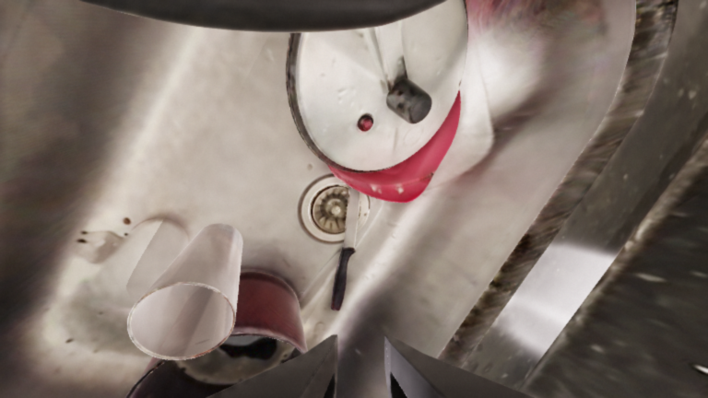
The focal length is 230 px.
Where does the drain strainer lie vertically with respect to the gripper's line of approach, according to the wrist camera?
up 2.3 inches
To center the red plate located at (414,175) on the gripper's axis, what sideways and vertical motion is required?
right 3.0 inches, up 3.9 inches
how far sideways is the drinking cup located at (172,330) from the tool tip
left 5.6 inches
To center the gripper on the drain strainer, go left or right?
left
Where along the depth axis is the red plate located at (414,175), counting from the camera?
approx. 11.8 inches
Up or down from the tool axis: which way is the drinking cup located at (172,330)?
down
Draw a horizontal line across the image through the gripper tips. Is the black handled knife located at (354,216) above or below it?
above
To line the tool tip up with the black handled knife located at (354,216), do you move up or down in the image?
up
